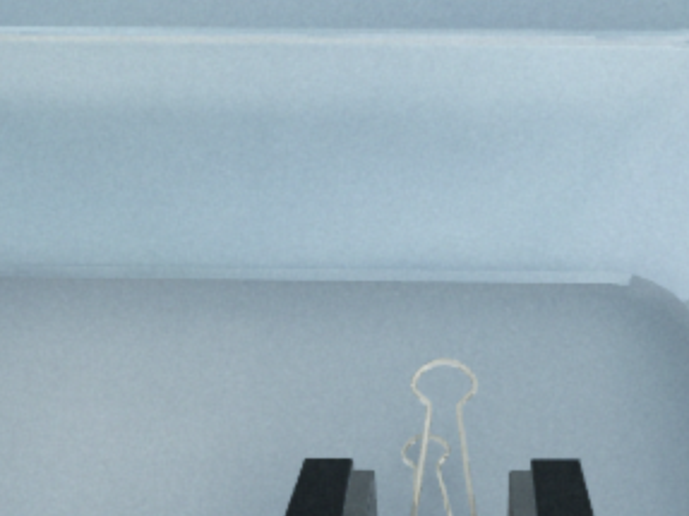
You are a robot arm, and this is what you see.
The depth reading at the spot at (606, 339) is 19.9 cm.
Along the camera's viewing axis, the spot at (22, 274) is 22.5 cm out.
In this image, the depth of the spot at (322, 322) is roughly 21.0 cm.
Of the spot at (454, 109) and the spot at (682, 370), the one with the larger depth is the spot at (682, 370).
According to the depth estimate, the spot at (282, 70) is 15.0 cm from the camera.
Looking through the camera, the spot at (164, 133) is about 16.9 cm away.
